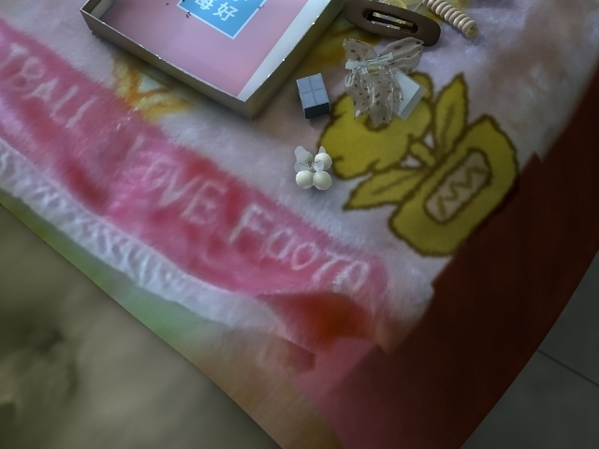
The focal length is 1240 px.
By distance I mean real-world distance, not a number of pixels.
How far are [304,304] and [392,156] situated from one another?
19.6 cm

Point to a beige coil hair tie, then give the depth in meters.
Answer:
[439, 7], 1.399 meters

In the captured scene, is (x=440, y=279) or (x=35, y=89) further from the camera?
(x=35, y=89)

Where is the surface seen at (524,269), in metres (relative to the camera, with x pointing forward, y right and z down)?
(1.445, 0.262, 0.053)

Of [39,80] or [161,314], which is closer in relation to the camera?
[161,314]

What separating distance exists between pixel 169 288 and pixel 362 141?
26.3cm

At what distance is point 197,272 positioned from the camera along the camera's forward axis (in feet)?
4.21

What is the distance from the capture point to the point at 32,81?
55.27 inches

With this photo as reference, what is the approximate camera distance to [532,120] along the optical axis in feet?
4.56

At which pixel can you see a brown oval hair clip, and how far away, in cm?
(359,11), 139.6 cm

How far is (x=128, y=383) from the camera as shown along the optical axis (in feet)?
4.10

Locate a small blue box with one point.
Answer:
(309, 95)

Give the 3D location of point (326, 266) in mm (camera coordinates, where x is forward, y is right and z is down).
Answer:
(1284, 28, 43)

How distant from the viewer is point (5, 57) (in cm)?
141.5

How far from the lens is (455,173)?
1.34m

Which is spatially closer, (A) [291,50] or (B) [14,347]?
(B) [14,347]

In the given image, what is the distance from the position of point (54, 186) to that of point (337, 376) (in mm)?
370

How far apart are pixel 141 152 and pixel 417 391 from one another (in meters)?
0.40

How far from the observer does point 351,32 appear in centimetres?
141.4

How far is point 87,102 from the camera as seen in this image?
1390 millimetres
